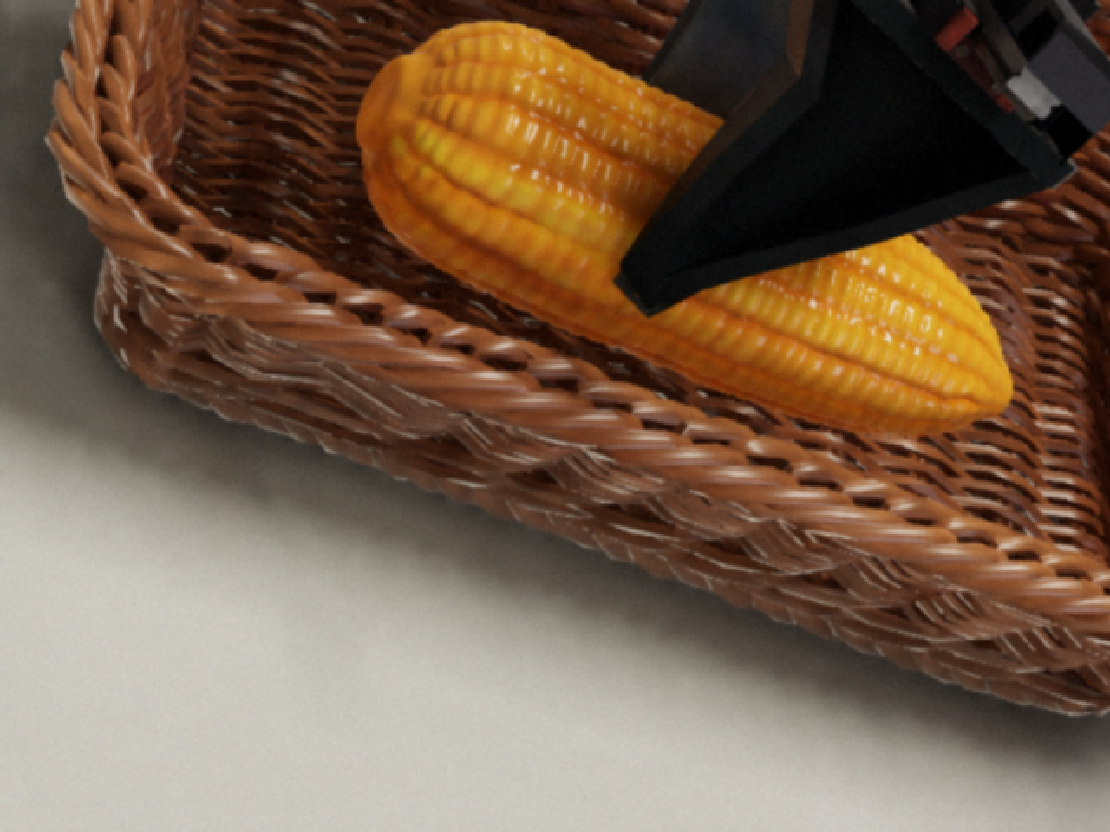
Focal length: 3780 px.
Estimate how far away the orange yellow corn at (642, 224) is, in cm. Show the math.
Real span: about 13.5 cm
Opposite edges: (367, 91), (1009, 403)
Apparent span = sqrt((1009 - 367)^2 + (403 - 91)^2) = 714 px
Depth = focal length * real span / apparent span = 3780 * 13.5 / 714 = 71.5 cm
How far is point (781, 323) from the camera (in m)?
0.693
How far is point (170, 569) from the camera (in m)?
0.686
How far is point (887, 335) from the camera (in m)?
0.699
